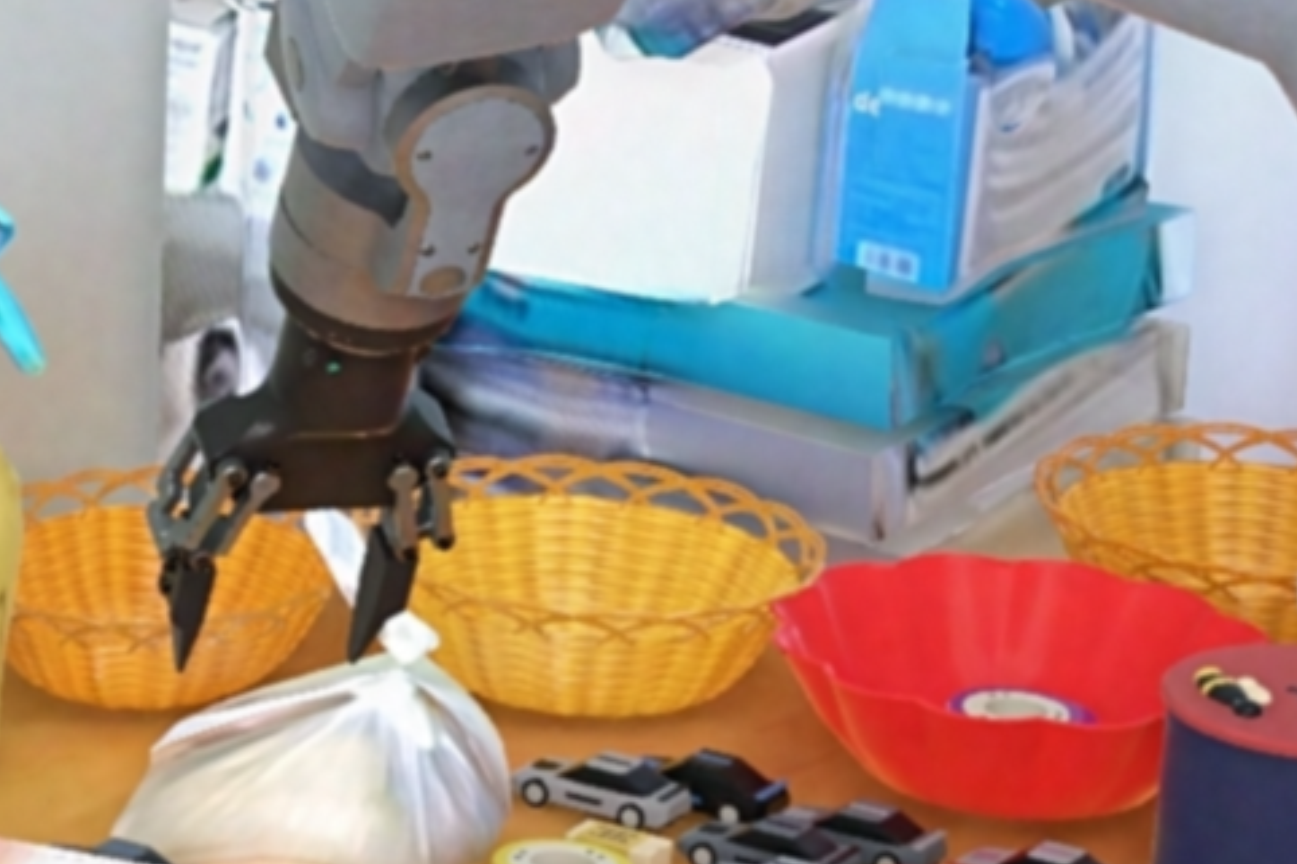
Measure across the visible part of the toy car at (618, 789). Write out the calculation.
Real size ≈ 6.9 cm
Edge pixels: (519, 767), (691, 806)
Apparent size = √((691 - 519)² + (806 - 767)²) = 176 px
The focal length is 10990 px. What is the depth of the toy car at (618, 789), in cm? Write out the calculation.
Distance = focal length · real size / apparent size = 10990 · 6.9 / 176 = 430.9 cm
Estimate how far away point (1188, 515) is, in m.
4.477
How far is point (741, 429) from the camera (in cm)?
437.6
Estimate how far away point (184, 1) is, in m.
4.348
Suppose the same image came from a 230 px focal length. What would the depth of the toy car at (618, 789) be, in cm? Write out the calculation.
Distance = focal length · real size / apparent size = 230 · 6.9 / 176 = 9.0 cm
